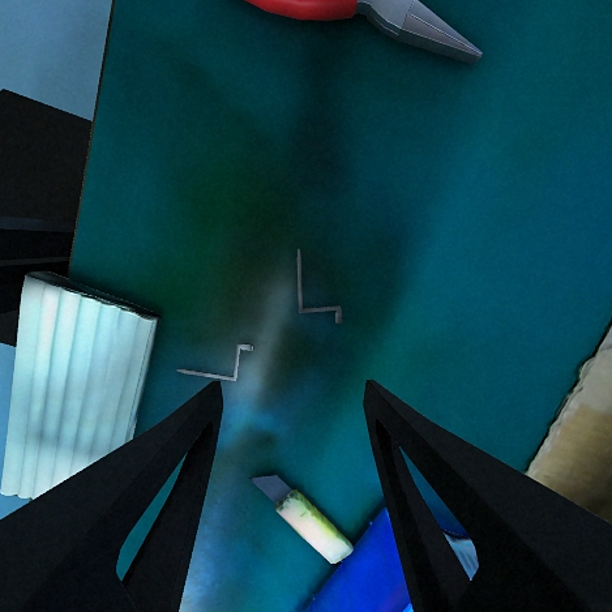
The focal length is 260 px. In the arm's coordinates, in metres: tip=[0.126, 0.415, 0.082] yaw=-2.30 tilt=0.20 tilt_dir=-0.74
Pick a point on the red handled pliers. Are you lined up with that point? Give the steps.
Red handled pliers: pixel (413, 22)
Where the gripper would land: (291, 331)
Gap right in the picture ≈ 0.062 m
Gap up in the picture ≈ 0.174 m
Picture right, in the arm's axes = (cos(yaw), sin(yaw)) = (cos(-2.30), sin(-2.30)) = (-0.666, -0.746)
Picture up, in the arm's axes = (-sin(yaw), cos(yaw)) = (0.746, -0.666)
Move = gap right × picture right + gap up × picture up = 0.062 × (-0.666, -0.746) + 0.174 × (0.746, -0.666) = (0.089, -0.162) m
Target = tip + move = (0.126, 0.415) + (0.089, -0.162) = (0.215, 0.253) m
Length of the move = √(0.089² + (-0.162)²) = 0.185 m
Lined up (within 0.02 m)? 0.185 ≥ 0.02, so no
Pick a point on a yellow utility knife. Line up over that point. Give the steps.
Yellow utility knife: pixel (330, 540)
Where the gripper would land: (291, 331)
Gap right in the picture ≈ 0.032 m
Gap up in the picture ≈ -0.175 m
Picture right, in the arm's axes = (cos(yaw), sin(yaw)) = (cos(-2.30), sin(-2.30)) = (-0.666, -0.746)
Picture up, in the arm's axes = (-sin(yaw), cos(yaw)) = (0.746, -0.666)
Move = gap right × picture right + gap up × picture up = 0.032 × (-0.666, -0.746) + (-0.175) × (0.746, -0.666) = (-0.152, 0.093) m
Target = tip + move = (0.126, 0.415) + (-0.152, 0.093) = (-0.026, 0.508) m
Length of the move = √((-0.152)² + 0.093²) = 0.178 m
Lined up before the move (within 0.02 m)? 0.178 ≥ 0.02, so no
